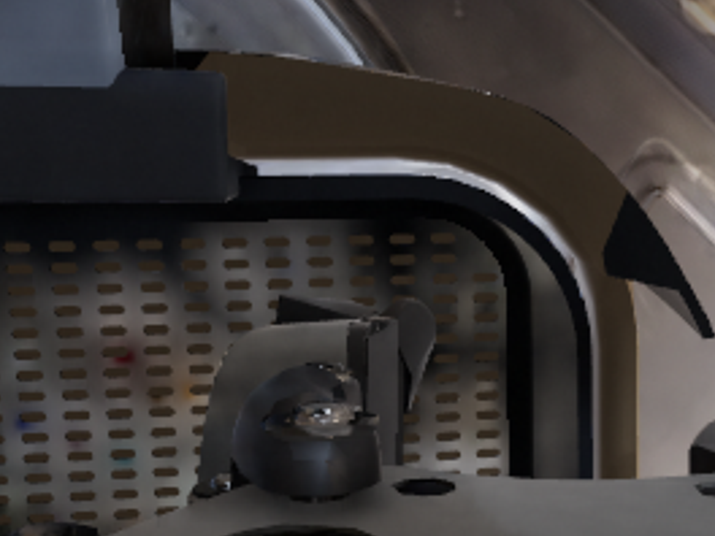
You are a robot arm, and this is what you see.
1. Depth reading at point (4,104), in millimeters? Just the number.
161
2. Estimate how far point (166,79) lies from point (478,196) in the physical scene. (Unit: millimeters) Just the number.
67
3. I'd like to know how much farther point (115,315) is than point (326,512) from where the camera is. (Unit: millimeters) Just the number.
226
